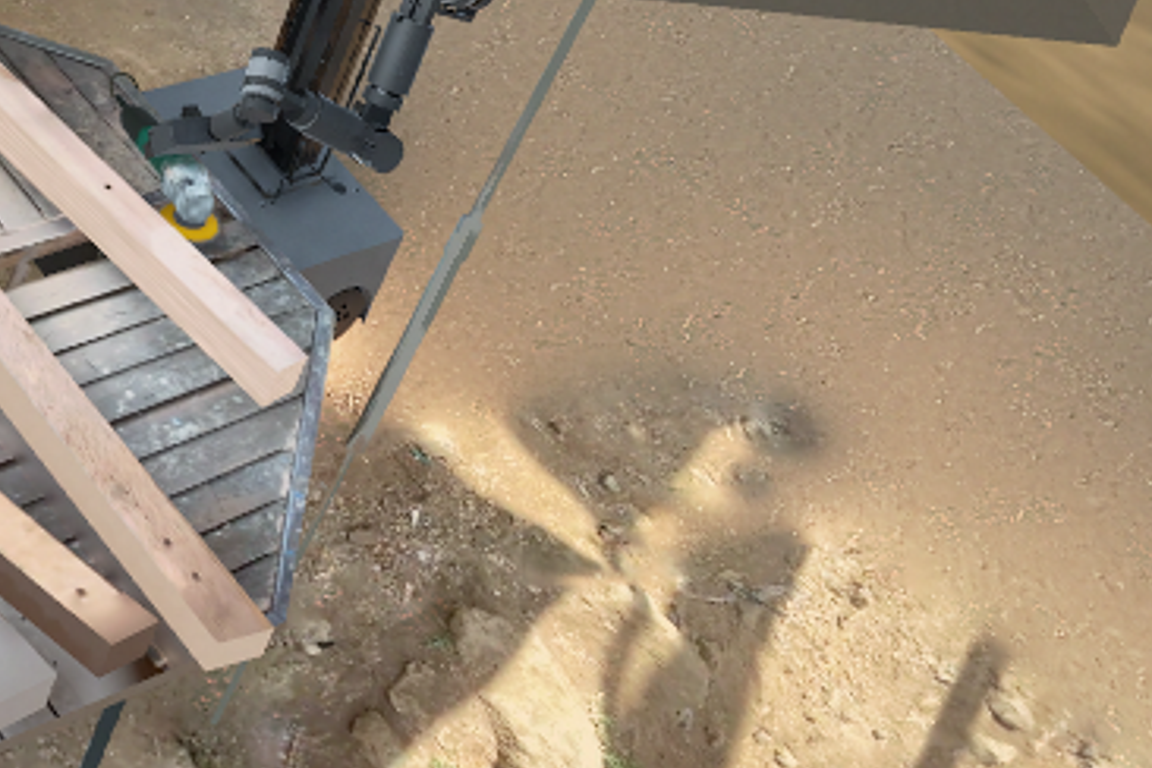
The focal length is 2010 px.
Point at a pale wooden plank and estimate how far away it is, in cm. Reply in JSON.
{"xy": [231, 328], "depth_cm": 302.6}
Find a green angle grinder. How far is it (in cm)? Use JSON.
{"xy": [196, 193], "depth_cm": 321.7}
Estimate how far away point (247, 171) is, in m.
4.009
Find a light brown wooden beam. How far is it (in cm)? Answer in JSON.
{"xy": [33, 564], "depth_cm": 260.2}
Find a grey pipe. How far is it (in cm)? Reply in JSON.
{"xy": [417, 325], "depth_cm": 328.3}
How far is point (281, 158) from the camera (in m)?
4.009
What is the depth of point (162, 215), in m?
3.256
